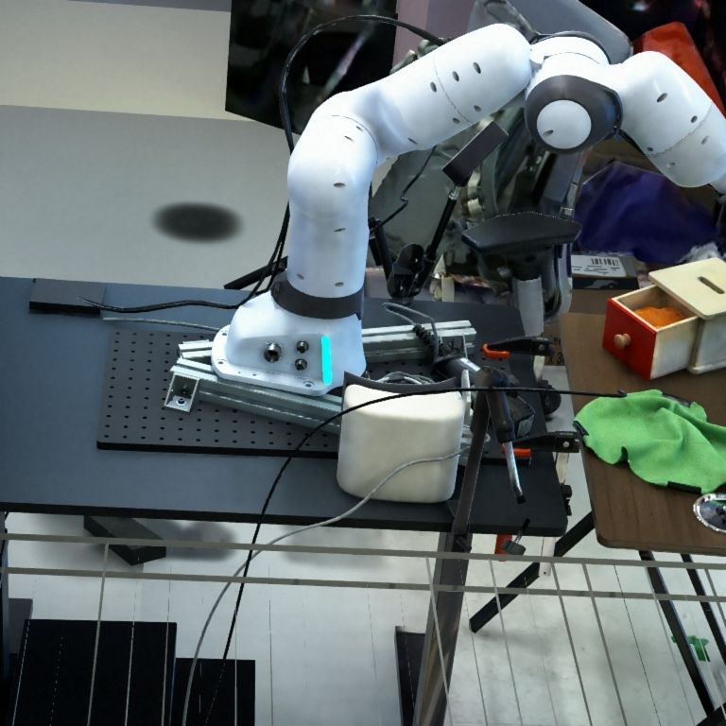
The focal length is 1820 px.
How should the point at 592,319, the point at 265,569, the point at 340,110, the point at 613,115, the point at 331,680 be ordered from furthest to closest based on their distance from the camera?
the point at 265,569, the point at 331,680, the point at 592,319, the point at 340,110, the point at 613,115

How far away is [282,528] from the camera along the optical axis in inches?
143.38

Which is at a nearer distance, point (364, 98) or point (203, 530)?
point (364, 98)

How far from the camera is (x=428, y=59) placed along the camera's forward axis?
2373 millimetres

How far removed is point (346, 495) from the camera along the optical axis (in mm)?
2478

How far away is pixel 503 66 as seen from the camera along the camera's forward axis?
2326mm

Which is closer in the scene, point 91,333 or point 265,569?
point 91,333

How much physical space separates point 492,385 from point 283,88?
1.700ft

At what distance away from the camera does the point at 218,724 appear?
2.986 meters

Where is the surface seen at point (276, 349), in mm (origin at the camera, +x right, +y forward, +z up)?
(-121, 2560, 19)

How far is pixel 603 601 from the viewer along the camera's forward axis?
3539mm

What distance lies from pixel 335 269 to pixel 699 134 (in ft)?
1.732

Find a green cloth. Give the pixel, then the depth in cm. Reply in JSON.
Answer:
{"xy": [682, 460], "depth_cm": 267.2}

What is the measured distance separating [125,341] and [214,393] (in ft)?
0.675

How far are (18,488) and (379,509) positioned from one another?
1.585ft

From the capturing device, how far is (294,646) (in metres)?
3.335

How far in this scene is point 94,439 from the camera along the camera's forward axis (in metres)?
2.539

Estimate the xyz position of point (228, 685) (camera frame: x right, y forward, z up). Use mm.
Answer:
(-227, 3067, -543)
